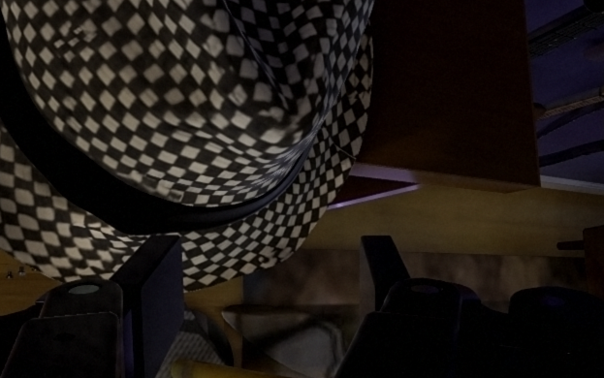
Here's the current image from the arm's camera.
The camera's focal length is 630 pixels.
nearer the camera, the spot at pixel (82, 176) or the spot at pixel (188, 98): spot at pixel (188, 98)
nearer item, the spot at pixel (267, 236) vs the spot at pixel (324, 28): spot at pixel (324, 28)
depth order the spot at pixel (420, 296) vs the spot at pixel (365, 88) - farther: spot at pixel (365, 88)
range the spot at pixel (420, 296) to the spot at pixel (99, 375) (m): 0.05
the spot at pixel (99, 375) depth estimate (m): 0.07
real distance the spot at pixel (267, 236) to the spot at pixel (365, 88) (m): 0.11
